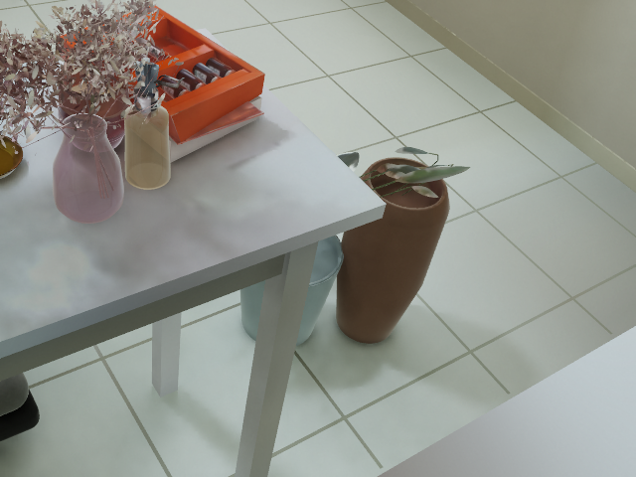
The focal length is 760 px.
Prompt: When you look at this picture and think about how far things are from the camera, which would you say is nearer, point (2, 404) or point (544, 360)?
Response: point (2, 404)

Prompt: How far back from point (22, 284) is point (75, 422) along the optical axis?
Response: 0.844 m

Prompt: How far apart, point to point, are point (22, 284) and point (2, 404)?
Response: 0.771 m

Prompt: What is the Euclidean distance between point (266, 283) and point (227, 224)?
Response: 0.180 m

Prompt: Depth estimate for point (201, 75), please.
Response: 1.046 m

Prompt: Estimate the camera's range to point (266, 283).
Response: 1.076 m

